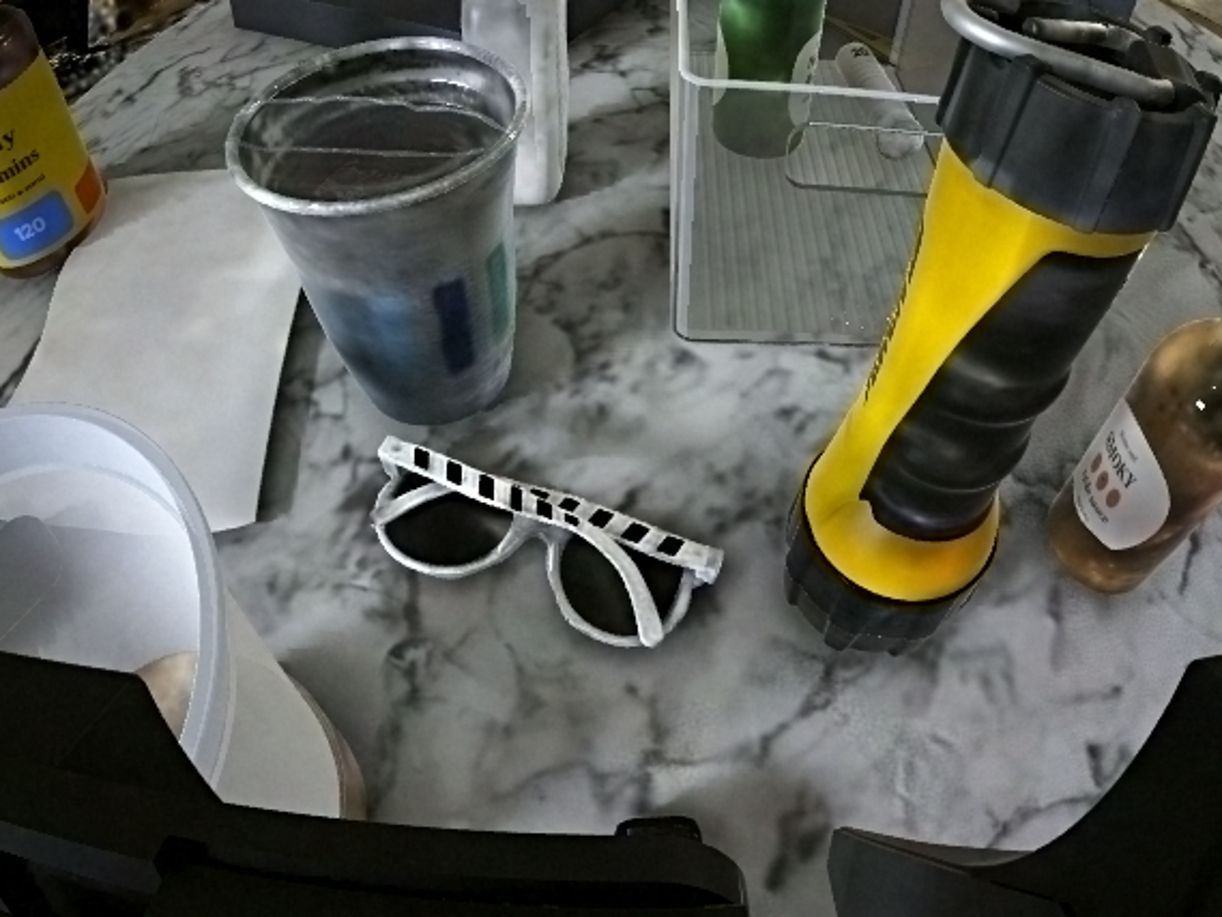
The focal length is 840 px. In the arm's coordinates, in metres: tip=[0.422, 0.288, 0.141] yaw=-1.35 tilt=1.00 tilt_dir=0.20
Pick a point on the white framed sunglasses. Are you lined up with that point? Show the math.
White framed sunglasses: pixel (617, 552)
Going straight down, the gripper lands at: (652, 889)
Offset right in the picture ~ -0.009 m
Offset up in the picture ~ 0.105 m
Picture right, in the arm's axes = (cos(yaw), sin(yaw)) = (cos(-1.35), sin(-1.35)) = (0.219, -0.976)
Picture up, in the arm's axes = (-sin(yaw), cos(yaw)) = (0.976, 0.219)
Move = offset right * picture right + offset up * picture up = -0.009 * (0.219, -0.976) + 0.105 * (0.976, 0.219) = (0.101, 0.032) m
Goal = tip + move = (0.422, 0.288) + (0.101, 0.032) = (0.523, 0.320) m
Distance to move = sqrt(0.101**2 + 0.032**2) = 0.106 m
Lined up (within 0.02 m)? 0.106 >= 0.02, so no
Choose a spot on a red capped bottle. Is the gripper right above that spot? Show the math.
Red capped bottle: pixel (1218, 421)
Going straight down, the gripper lands at: (652, 889)
Offset right in the picture ~ 0.162 m
Offset up in the picture ~ 0.099 m
Picture right, in the arm's axes = (cos(yaw), sin(yaw)) = (cos(-1.35), sin(-1.35)) = (0.219, -0.976)
Picture up, in the arm's axes = (-sin(yaw), cos(yaw)) = (0.976, 0.219)
Move = offset right * picture right + offset up * picture up = 0.162 * (0.219, -0.976) + 0.099 * (0.976, 0.219) = (0.132, -0.136) m
Goal = tip + move = (0.422, 0.288) + (0.132, -0.136) = (0.554, 0.152) m
Distance to move = sqrt(0.132**2 + (-0.136)**2) = 0.190 m
Lined up (within 0.02 m)? 0.190 >= 0.02, so no
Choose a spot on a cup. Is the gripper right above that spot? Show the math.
Cup: pixel (406, 318)
Going straight down, the gripper lands at: (652, 889)
Offset right in the picture ~ -0.078 m
Offset up in the picture ~ 0.161 m
Picture right, in the arm's axes = (cos(yaw), sin(yaw)) = (cos(-1.35), sin(-1.35)) = (0.219, -0.976)
Picture up, in the arm's axes = (-sin(yaw), cos(yaw)) = (0.976, 0.219)
Move = offset right * picture right + offset up * picture up = -0.078 * (0.219, -0.976) + 0.161 * (0.976, 0.219) = (0.140, 0.111) m
Goal = tip + move = (0.422, 0.288) + (0.140, 0.111) = (0.562, 0.399) m
Distance to move = sqrt(0.140**2 + 0.111**2) = 0.179 m
Lined up (within 0.02 m)? 0.179 >= 0.02, so no
